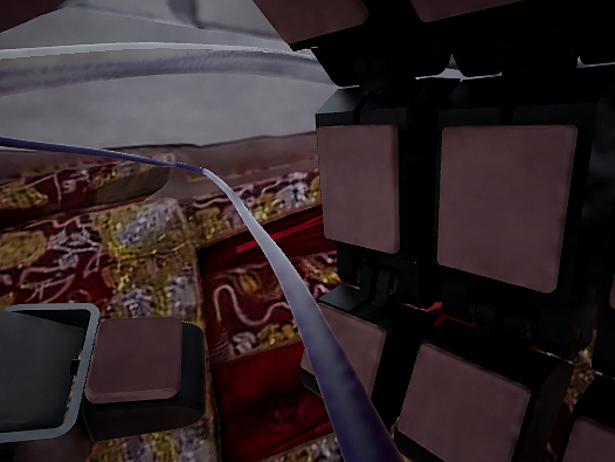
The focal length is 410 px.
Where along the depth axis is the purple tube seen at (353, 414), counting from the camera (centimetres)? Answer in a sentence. The purple tube seen at (353, 414) has a depth from the camera of 4 cm.
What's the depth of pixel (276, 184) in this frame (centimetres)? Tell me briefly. Pixel (276, 184) appears at a camera distance of 43 cm.
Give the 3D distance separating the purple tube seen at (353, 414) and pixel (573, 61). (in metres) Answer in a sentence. In the real scene, the purple tube seen at (353, 414) and pixel (573, 61) are separated by 0.08 m, point to point.
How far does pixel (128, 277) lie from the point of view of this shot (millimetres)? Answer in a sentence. From the viewpoint of this photo, pixel (128, 277) is 348 mm away.
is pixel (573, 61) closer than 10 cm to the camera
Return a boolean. True
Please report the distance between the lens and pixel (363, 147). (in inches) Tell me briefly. Along the camera's viewing axis, pixel (363, 147) is 4 in out.
